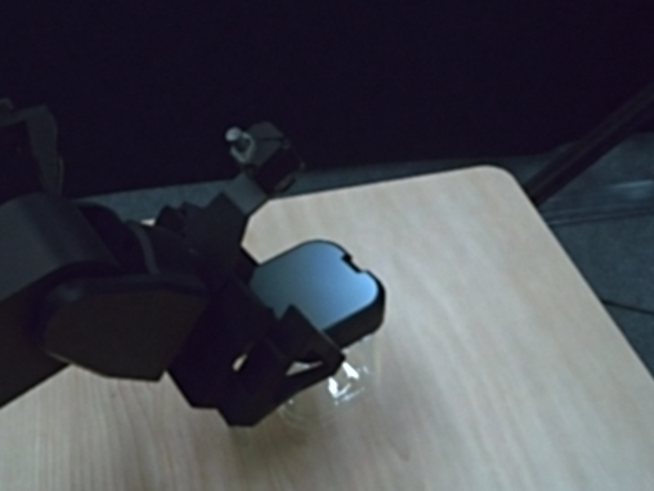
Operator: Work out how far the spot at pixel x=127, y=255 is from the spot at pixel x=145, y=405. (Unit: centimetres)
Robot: 20 cm
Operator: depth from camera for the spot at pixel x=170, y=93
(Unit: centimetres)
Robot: 166 cm
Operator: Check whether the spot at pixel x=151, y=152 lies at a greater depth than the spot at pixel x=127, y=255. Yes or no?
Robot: yes
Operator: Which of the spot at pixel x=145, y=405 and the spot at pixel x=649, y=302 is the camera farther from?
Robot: the spot at pixel x=649, y=302
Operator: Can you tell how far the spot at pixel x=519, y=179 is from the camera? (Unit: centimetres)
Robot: 177 cm
